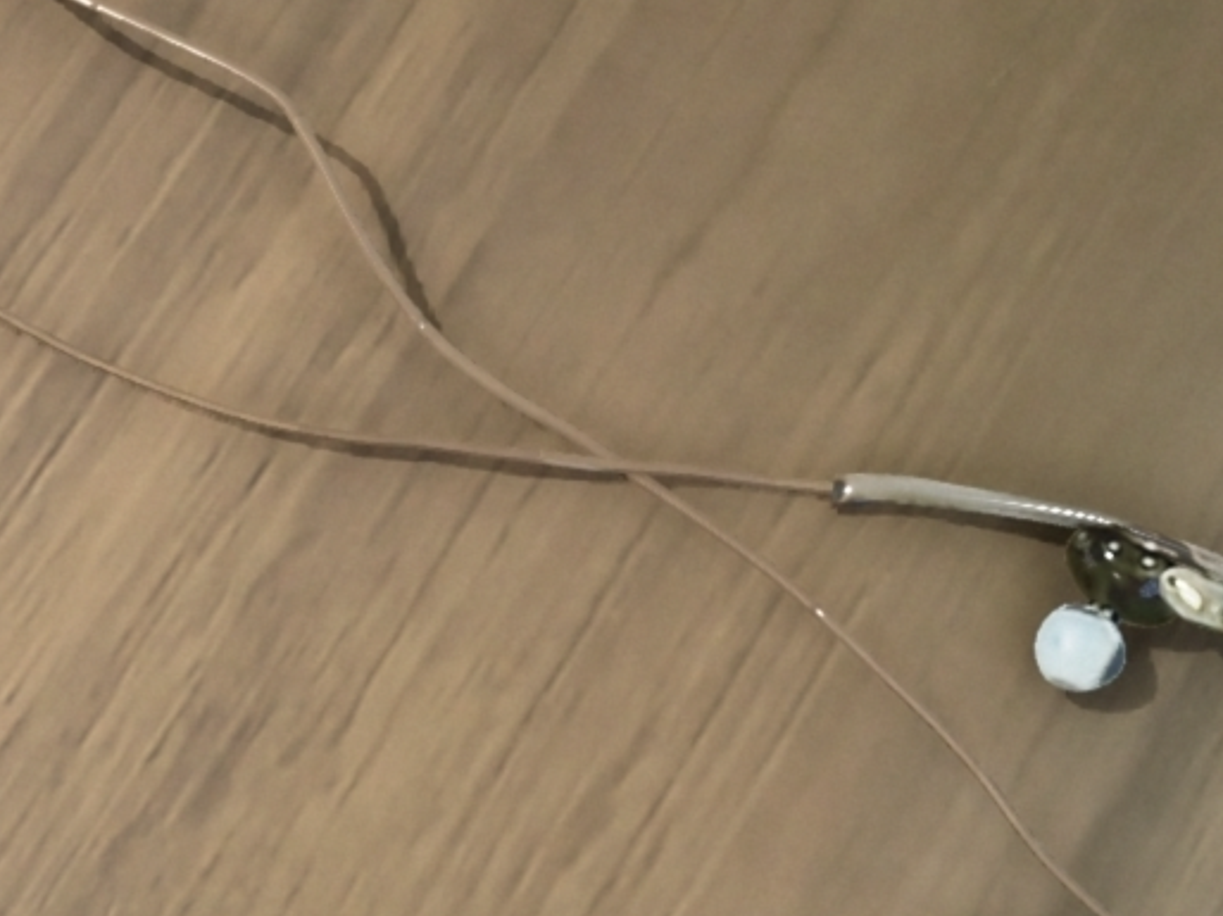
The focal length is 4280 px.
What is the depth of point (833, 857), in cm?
62.2
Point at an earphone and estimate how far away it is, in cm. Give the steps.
Position in the image: (1119, 569)
Edges: (1044, 675), (1098, 511)
Apparent size = sqrt((1098 - 1044)^2 + (675 - 511)^2) = 173 px
Actual size ≈ 2.6 cm
Distance = focal length * actual size / apparent size = 4280 * 2.6 / 173 = 64.3 cm
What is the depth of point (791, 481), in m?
0.640
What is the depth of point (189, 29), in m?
0.668
